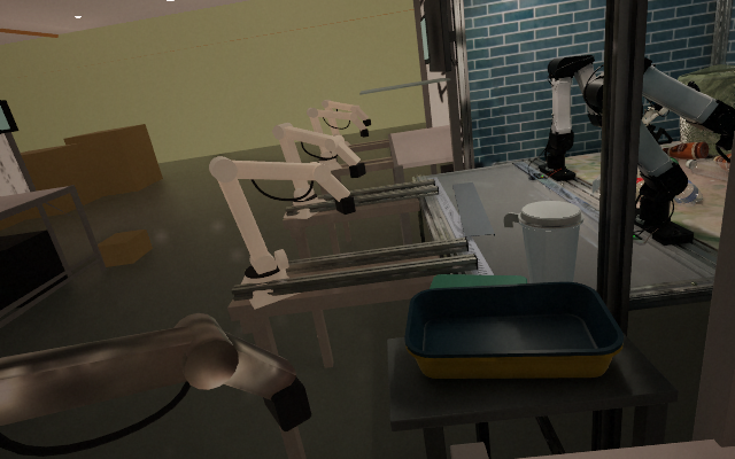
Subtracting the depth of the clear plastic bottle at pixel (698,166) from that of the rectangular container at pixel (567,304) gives -0.610 meters.
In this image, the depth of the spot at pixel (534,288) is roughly 0.777 meters.
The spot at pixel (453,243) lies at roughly 1.103 meters from the camera.
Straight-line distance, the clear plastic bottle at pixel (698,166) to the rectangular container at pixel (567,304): 0.993 meters.
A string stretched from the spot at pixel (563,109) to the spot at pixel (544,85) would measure 0.345 meters.
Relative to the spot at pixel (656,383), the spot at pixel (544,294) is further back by 0.170 meters.
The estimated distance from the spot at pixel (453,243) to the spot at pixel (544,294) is 0.353 meters.
